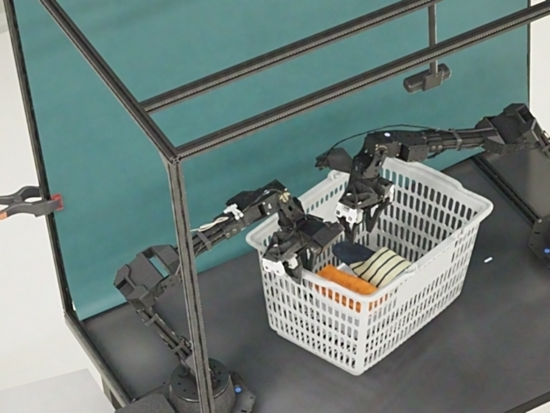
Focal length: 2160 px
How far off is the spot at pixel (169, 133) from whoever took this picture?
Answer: Around 4.57 meters
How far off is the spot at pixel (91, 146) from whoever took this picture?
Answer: Around 4.49 meters
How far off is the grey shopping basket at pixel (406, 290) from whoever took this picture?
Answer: Around 4.44 meters
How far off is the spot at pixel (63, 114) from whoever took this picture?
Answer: Around 4.40 meters
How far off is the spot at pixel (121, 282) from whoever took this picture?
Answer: Around 4.19 meters
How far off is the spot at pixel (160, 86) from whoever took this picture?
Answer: Around 4.48 meters
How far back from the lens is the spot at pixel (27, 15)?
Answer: Around 4.21 meters
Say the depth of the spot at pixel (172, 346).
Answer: Around 4.31 meters
